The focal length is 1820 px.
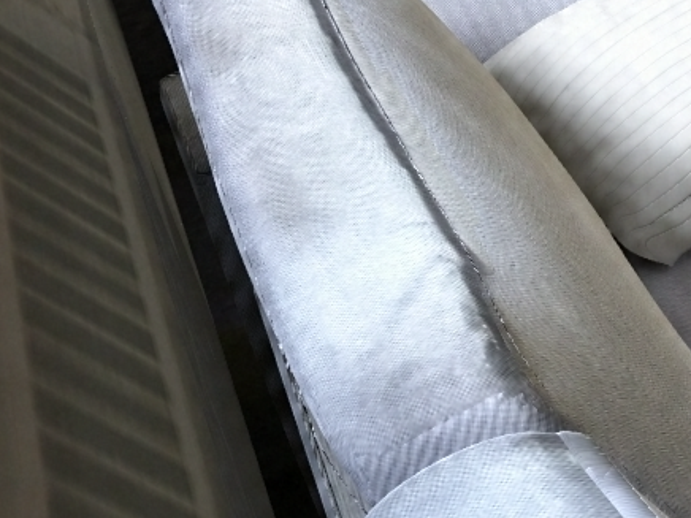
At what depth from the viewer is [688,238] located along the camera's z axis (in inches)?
60.84

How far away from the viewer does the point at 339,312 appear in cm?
82.0

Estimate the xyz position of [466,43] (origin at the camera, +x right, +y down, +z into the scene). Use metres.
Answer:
(0.116, -0.207, 1.749)

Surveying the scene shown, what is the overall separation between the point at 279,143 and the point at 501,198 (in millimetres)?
124

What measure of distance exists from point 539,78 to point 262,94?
0.606m

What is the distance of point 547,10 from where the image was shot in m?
1.769

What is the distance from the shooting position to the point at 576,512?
0.648 meters

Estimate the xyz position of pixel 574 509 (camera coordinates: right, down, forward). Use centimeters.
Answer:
(8.2, 9.0, 64.9)

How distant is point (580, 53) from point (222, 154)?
2.133 feet

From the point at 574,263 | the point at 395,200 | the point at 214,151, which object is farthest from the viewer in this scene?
the point at 214,151

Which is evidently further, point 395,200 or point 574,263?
point 574,263

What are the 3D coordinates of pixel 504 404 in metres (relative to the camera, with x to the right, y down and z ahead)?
(0.066, 0.061, 0.753)

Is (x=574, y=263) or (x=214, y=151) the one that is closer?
(x=574, y=263)

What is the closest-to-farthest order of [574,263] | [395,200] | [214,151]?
[395,200], [574,263], [214,151]

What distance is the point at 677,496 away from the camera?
2.670ft

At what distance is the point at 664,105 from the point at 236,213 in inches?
26.76

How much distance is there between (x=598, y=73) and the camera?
1.577 meters

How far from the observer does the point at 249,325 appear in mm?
1755

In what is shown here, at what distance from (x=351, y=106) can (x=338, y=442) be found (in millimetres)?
288

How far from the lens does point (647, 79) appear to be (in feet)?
5.103

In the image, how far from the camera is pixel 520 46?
1632 mm

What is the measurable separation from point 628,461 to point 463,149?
278 millimetres
